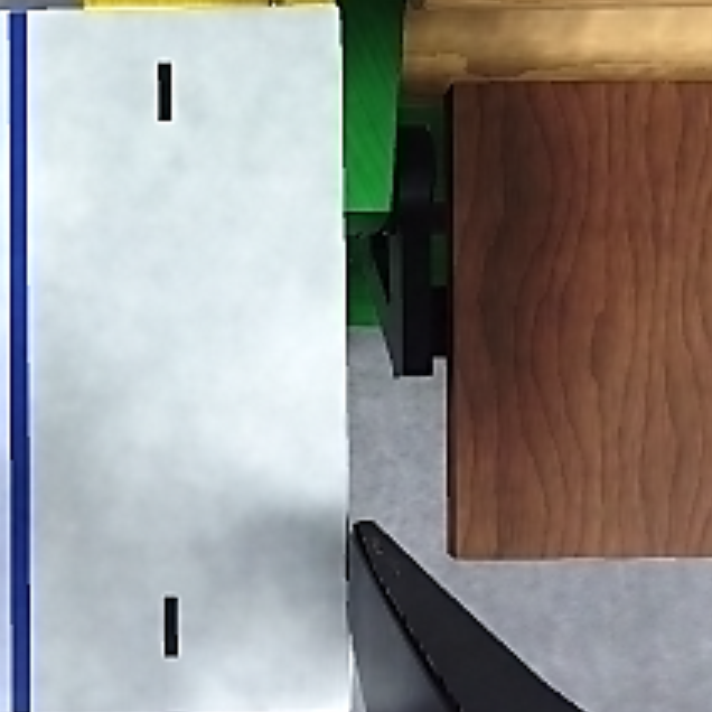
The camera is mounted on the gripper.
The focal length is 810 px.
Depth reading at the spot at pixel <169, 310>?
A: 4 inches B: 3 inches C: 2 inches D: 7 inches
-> A
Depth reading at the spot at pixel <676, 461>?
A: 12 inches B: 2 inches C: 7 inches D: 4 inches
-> C
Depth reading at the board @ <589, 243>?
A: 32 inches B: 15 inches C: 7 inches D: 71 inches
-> C
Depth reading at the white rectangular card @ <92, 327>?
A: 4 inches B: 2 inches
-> A
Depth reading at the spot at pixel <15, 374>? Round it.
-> 4 inches.
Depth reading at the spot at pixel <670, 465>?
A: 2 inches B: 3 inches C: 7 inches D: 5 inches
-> C
